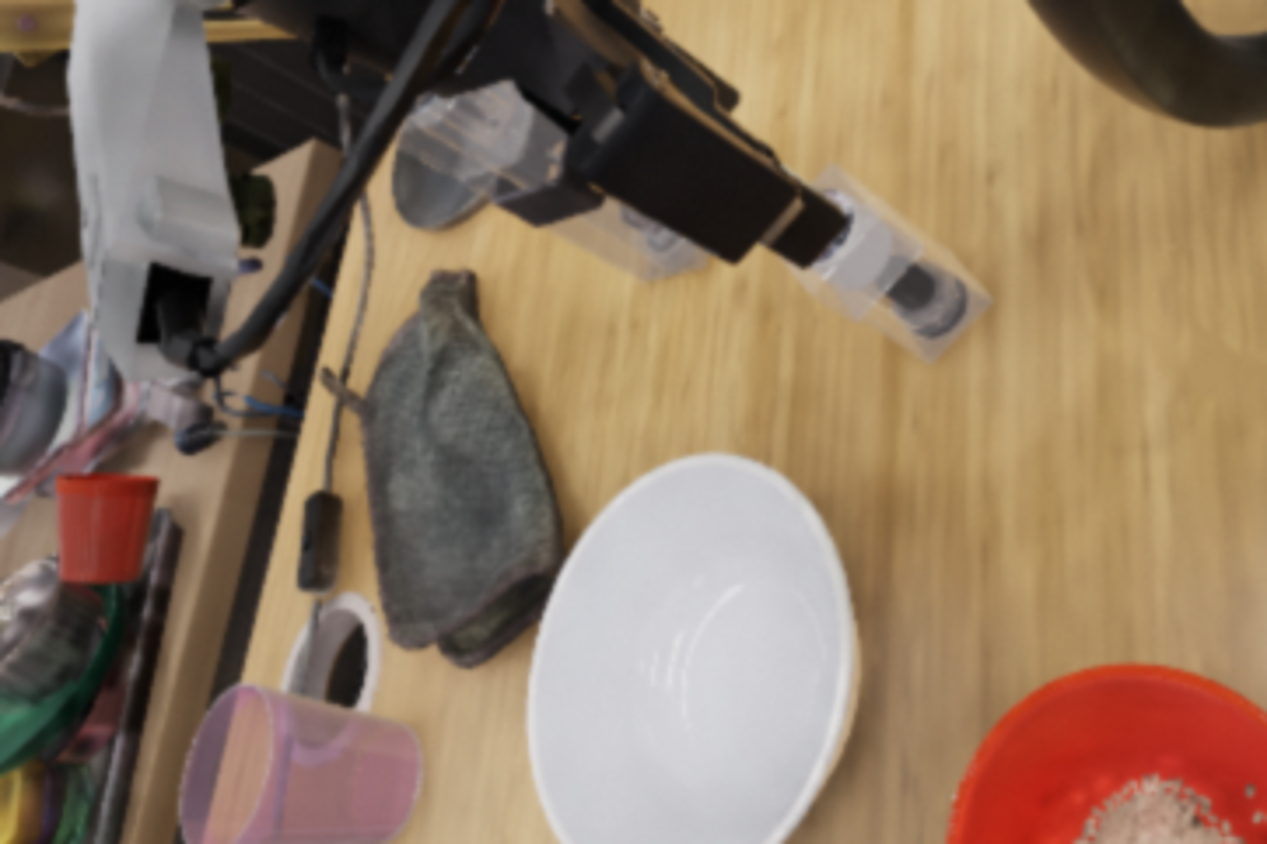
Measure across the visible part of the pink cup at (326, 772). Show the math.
True size ~ 10.6 cm
Edge pixels: (185, 772), (422, 772)
Size in the image = 422 - 185 = 237 px
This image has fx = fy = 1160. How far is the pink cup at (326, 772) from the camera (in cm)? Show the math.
Depth = focal length * true size / size in the image = 1160 * 10.6 / 237 = 51.9 cm
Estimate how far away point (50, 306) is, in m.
1.42
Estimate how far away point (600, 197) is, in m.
0.50
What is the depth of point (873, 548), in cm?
44.3
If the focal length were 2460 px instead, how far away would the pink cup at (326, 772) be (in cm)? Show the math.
Depth = focal length * true size / size in the image = 2460 * 10.6 / 237 = 110.0 cm
